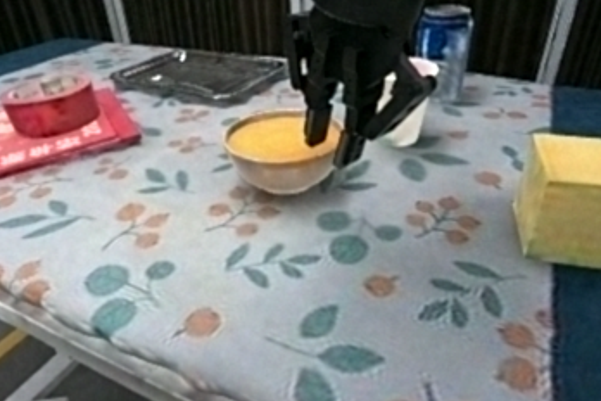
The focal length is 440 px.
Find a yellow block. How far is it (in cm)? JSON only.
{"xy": [581, 218], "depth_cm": 30.0}
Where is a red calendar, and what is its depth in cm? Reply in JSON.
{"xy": [4, 156], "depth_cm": 49.6}
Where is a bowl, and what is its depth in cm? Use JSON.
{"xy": [265, 175], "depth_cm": 38.0}
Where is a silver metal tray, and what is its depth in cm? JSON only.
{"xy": [199, 64], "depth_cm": 80.4}
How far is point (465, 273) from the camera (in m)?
0.318
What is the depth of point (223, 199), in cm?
41.7
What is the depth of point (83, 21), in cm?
106.3
